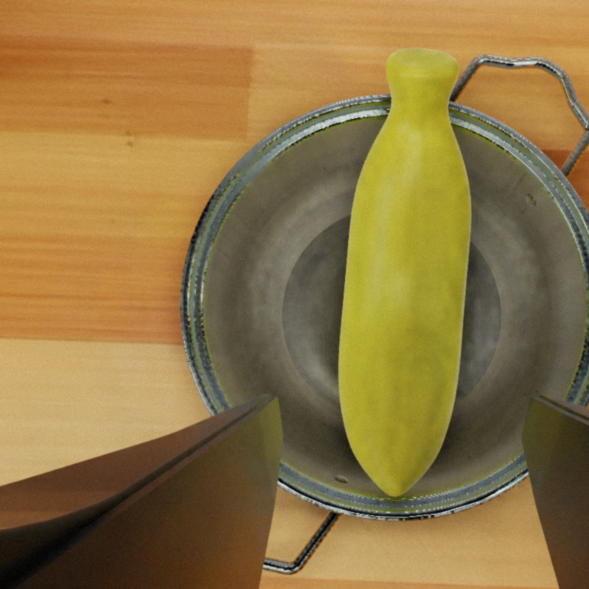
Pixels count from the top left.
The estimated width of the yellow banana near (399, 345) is 2.9 cm.
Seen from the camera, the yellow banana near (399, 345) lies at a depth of 14.7 cm.
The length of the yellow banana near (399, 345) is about 9.4 cm.
